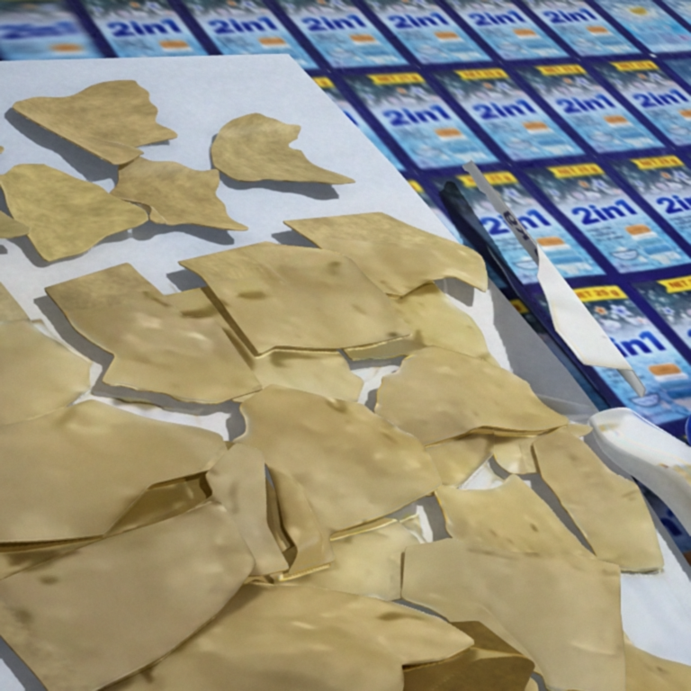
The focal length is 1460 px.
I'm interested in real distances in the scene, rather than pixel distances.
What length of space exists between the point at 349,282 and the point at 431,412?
104 mm

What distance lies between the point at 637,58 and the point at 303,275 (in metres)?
0.486

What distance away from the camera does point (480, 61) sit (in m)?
1.093

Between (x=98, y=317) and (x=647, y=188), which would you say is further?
(x=647, y=188)

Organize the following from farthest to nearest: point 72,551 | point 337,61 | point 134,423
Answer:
point 337,61 → point 134,423 → point 72,551

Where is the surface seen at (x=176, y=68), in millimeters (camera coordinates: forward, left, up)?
(965, 112, 183)

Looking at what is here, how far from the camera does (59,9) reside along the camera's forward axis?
987mm

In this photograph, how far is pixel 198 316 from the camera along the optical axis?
75.5 cm

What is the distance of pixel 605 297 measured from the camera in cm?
88.8

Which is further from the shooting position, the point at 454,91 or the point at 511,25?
the point at 511,25

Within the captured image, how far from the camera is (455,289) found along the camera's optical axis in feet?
2.794

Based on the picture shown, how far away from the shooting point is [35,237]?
777 mm

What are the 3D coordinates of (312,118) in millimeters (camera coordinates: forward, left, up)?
(961, 22, 150)

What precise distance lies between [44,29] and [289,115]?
17.2 cm

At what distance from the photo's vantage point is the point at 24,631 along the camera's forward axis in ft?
1.903

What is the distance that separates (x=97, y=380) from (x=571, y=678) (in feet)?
0.874

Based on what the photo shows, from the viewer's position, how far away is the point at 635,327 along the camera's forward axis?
2.860 ft

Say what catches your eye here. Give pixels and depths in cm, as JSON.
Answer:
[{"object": "thin tan chip", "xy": [255, 145], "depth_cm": 91.5}]
